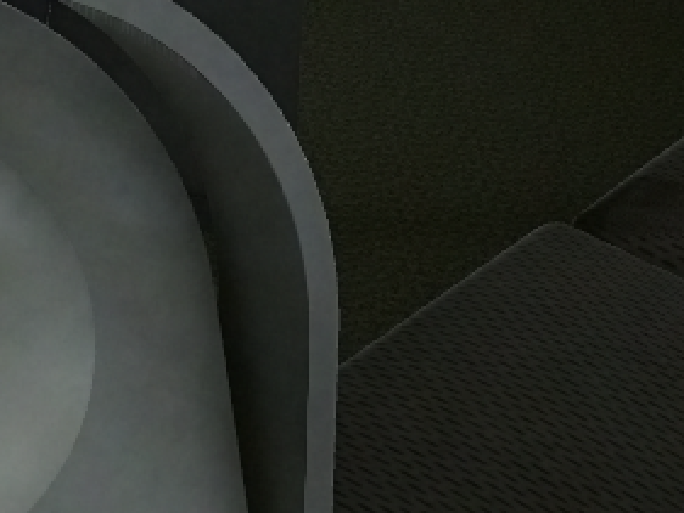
[request] Tell me how far into the scene the spot at (103, 414) sits, measured from the camera. Round it.
[reply] 23 cm.
[request] Depth of the spot at (522, 482) from the viewer? Round it.
[reply] 118 cm.
[request] How much distance separates the camera from the spot at (234, 331)? Round it.
[reply] 24 cm.
[request] How far into the scene is the spot at (456, 309), counting from the camera? Round it.
[reply] 138 cm.
[request] I want to know how far the spot at (317, 504) is from the camera. Round it.
[reply] 24 cm.
[request] How far off is the spot at (181, 115) from whoever took this picture? Round it.
[reply] 23 cm.
[request] What is the Euclidean distance between the spot at (234, 331) and the spot at (317, 504)? Round it.
[reply] 3 cm.
[request] distance the spot at (456, 309) and the spot at (176, 8)
Round it.
[reply] 119 cm.
